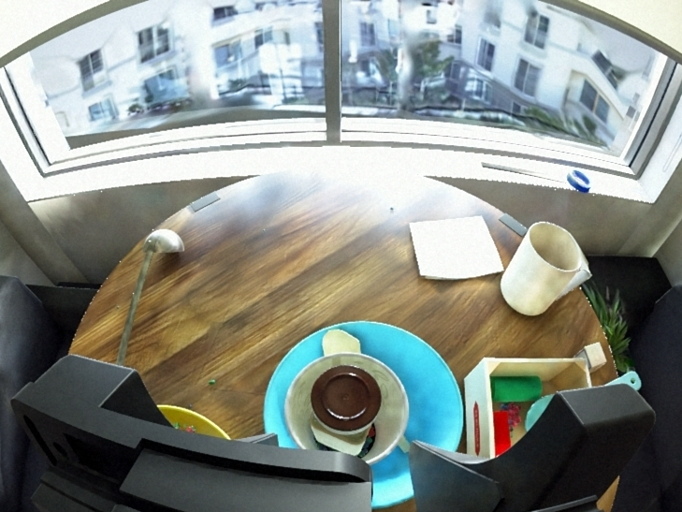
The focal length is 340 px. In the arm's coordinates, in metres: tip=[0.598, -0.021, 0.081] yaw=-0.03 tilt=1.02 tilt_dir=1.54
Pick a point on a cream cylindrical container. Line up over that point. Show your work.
Cream cylindrical container: at (559, 261)
Going straight down, the gripper lands at: (342, 463)
Gap right in the image: about 0.277 m
Gap up in the image: about 0.239 m
Image right, in the arm's axes = (cos(yaw), sin(yaw)) = (cos(-0.03), sin(-0.03)) = (1.000, -0.030)
Image up, in the arm's axes = (-sin(yaw), cos(yaw)) = (0.030, 1.000)
Move = gap right * image right + gap up * image up = 0.277 * (1.000, -0.030) + 0.239 * (0.030, 1.000) = (0.284, 0.231) m
Goal = tip + move = (0.598, -0.021) + (0.284, 0.231) = (0.882, 0.210) m
Length of the move = sqrt(0.284^2 + 0.231^2) = 0.366 m
Lined up before moving (within 0.02 m)? 0.366 >= 0.02, so no
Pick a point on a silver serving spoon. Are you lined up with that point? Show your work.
Silver serving spoon: at (168, 241)
Going straight down, the gripper lands at: (342, 463)
Gap right in the image: about -0.255 m
Gap up in the image: about 0.251 m
Image right, in the arm's axes = (cos(yaw), sin(yaw)) = (cos(-0.03), sin(-0.03)) = (1.000, -0.030)
Image up, in the arm's axes = (-sin(yaw), cos(yaw)) = (0.030, 1.000)
Move = gap right * image right + gap up * image up = -0.255 * (1.000, -0.030) + 0.251 * (0.030, 1.000) = (-0.247, 0.259) m
Goal = tip + move = (0.598, -0.021) + (-0.247, 0.259) = (0.351, 0.238) m
Length of the move = sqrt((-0.247)^2 + 0.259^2) = 0.358 m
Lined up (within 0.02 m)? 0.358 >= 0.02, so no
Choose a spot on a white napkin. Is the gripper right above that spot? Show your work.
White napkin: at (454, 237)
Going straight down, the gripper lands at: (342, 463)
Gap right in the image: about 0.148 m
Gap up in the image: about 0.323 m
Image right, in the arm's axes = (cos(yaw), sin(yaw)) = (cos(-0.03), sin(-0.03)) = (1.000, -0.030)
Image up, in the arm's axes = (-sin(yaw), cos(yaw)) = (0.030, 1.000)
Move = gap right * image right + gap up * image up = 0.148 * (1.000, -0.030) + 0.323 * (0.030, 1.000) = (0.158, 0.319) m
Goal = tip + move = (0.598, -0.021) + (0.158, 0.319) = (0.756, 0.298) m
Length of the move = sqrt(0.158^2 + 0.319^2) = 0.356 m
Lined up (within 0.02 m)? 0.356 >= 0.02, so no
